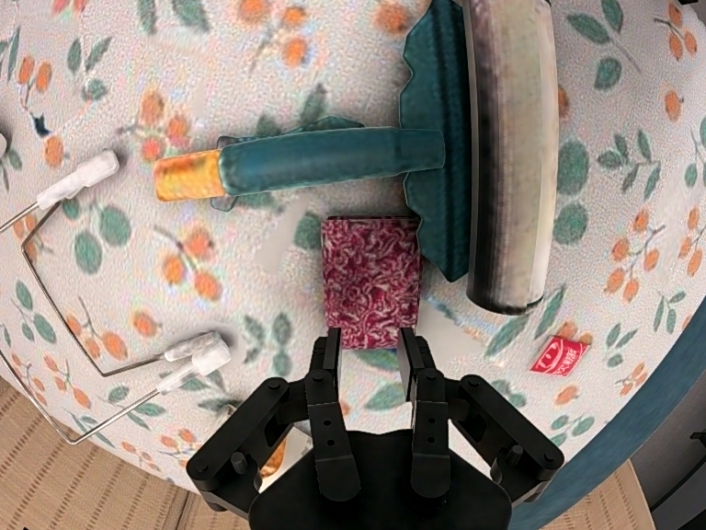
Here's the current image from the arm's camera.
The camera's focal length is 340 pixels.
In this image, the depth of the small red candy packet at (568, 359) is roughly 0.225 m.
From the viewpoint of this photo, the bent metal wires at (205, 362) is 0.201 m away.
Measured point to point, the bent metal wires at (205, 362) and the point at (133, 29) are 0.223 m apart.
